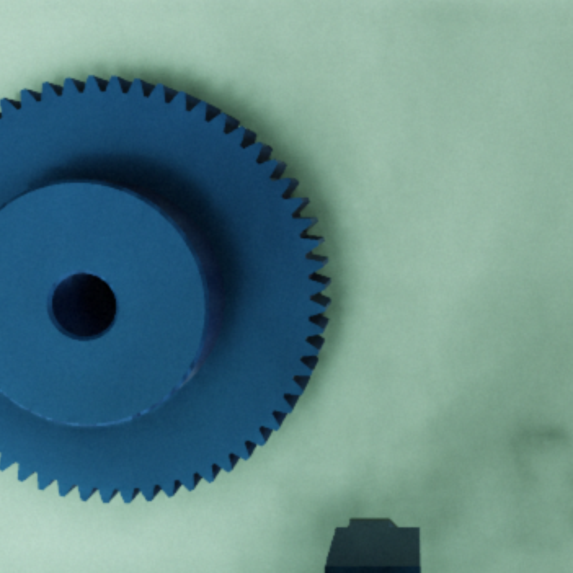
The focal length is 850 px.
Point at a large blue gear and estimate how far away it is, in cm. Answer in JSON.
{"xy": [188, 291], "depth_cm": 11.3}
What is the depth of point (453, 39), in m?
0.130
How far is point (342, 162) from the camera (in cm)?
13.2
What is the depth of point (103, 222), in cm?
11.2
